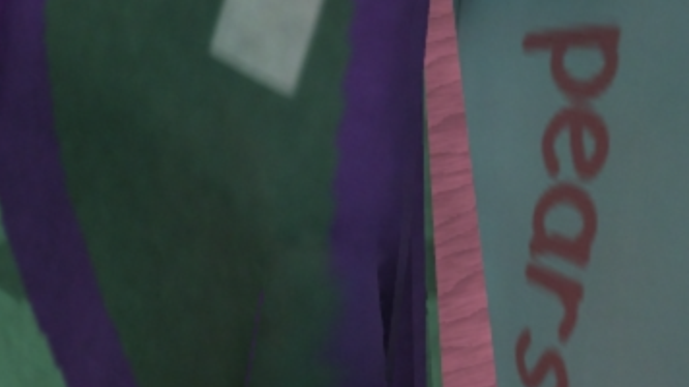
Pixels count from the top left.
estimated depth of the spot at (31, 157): 133 mm.
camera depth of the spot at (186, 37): 114 mm.
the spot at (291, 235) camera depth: 97 mm.
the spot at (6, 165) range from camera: 137 mm.
